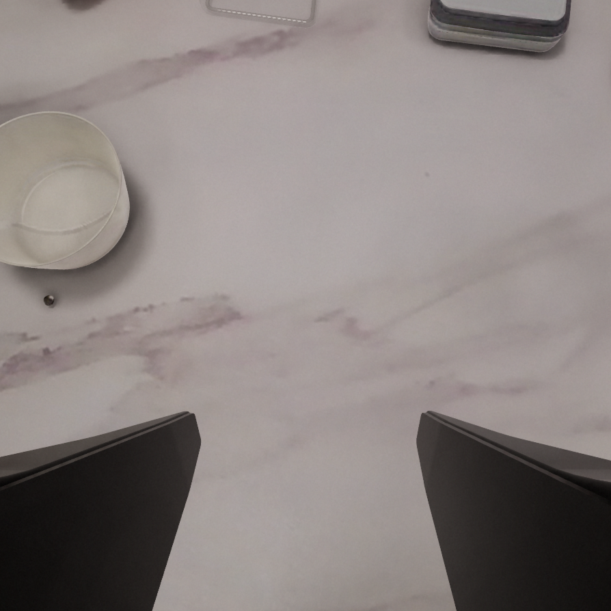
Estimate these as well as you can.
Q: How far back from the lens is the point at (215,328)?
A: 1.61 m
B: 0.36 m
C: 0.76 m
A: B
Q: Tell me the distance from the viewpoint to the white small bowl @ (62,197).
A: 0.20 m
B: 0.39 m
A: B
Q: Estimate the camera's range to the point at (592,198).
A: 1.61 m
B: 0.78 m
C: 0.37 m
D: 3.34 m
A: C
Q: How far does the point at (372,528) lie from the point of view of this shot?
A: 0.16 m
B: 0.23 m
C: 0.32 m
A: C
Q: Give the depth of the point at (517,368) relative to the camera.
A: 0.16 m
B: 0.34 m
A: B
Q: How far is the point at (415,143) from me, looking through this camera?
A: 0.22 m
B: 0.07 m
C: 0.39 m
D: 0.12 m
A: C
